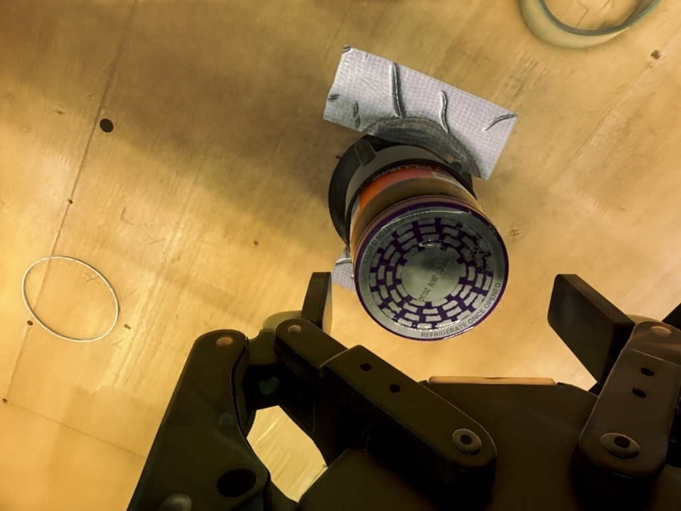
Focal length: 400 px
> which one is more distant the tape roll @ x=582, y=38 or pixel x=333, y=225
pixel x=333, y=225
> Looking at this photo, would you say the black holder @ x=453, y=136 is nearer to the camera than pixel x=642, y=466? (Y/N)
N
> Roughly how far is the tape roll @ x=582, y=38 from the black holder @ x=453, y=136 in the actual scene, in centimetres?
8.9 centimetres
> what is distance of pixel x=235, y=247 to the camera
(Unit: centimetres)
31.9 centimetres
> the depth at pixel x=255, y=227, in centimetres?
31.2 centimetres
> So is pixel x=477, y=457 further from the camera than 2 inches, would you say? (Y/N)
Y
